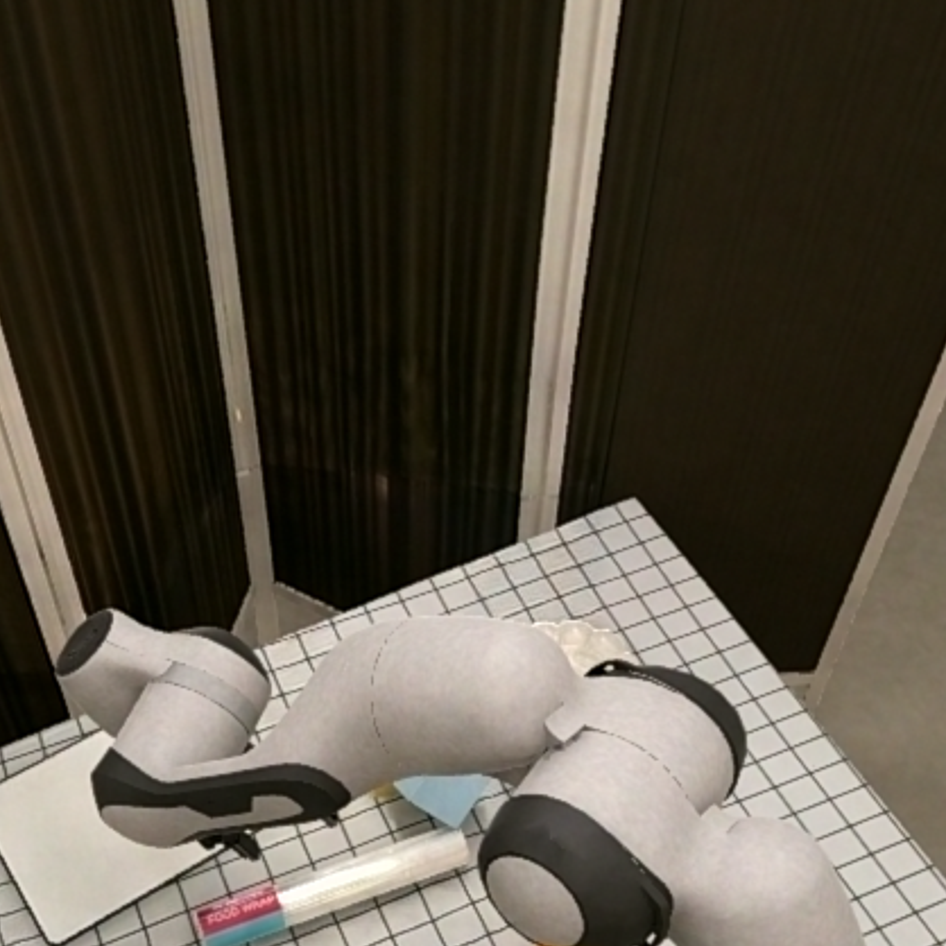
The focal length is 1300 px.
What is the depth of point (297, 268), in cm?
183.2
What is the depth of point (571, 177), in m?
1.492
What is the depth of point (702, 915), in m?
0.769
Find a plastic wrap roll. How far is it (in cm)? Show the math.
Location: (379, 874)
Opposite edges: (199, 934), (466, 843)
Size in the image = √((466 - 199)² + (934 - 843)²) = 282 px
True size ≈ 29.8 cm
Distance = focal length · true size / size in the image = 1300 · 29.8 / 282 = 137.4 cm
